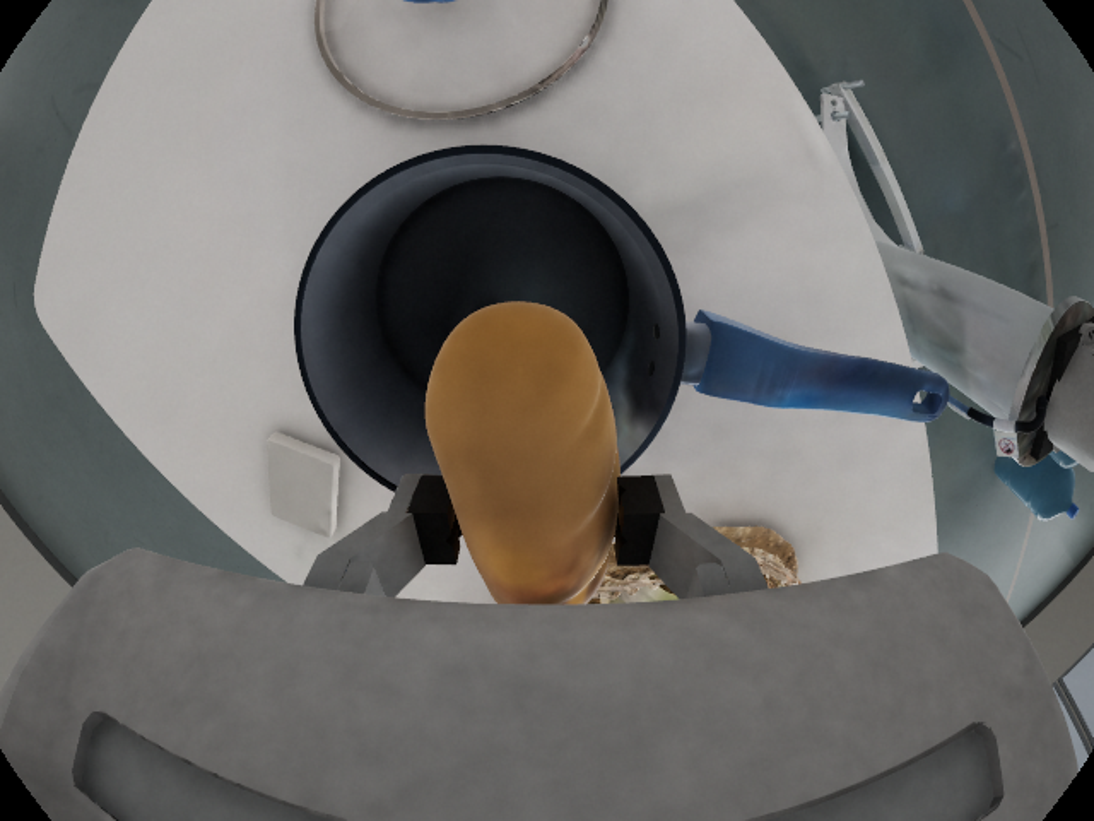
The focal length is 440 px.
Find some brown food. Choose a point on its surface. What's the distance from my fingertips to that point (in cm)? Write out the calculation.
Where the fingertips would meet: pixel (537, 492), depth ~ 11.7 cm
Brown food: pixel (518, 525), depth ~ 8.3 cm
Ahead = object depth - fingertip depth = 8.3 - 11.7 = -3.4 cm
Right of the fingertips ~ -0.3 cm
Down from the fingertips ~ 0.0 cm
Total distance = sqrt(ahead**2 + right**2 + down**2) = sqrt((-3.4)**2 + (-0.3)**2 + 0.0**2) = 3.4 cm
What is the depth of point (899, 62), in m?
0.641
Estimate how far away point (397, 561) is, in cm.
9.4
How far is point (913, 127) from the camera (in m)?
0.728
